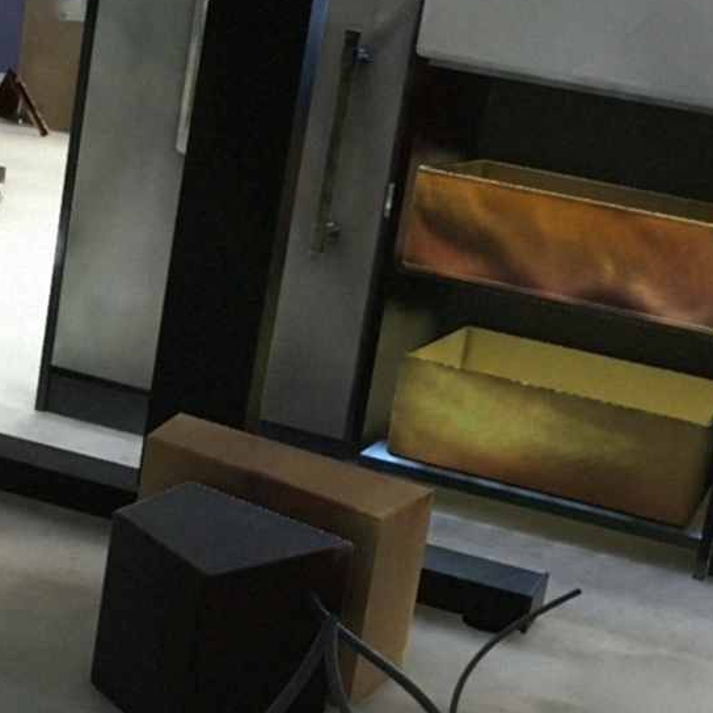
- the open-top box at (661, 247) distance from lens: 144 centimeters
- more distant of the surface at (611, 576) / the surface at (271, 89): the surface at (611, 576)
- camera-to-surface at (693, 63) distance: 141 centimeters
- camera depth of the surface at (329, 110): 153 centimeters
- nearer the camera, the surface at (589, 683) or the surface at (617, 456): the surface at (589, 683)
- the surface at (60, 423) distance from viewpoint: 165 centimeters
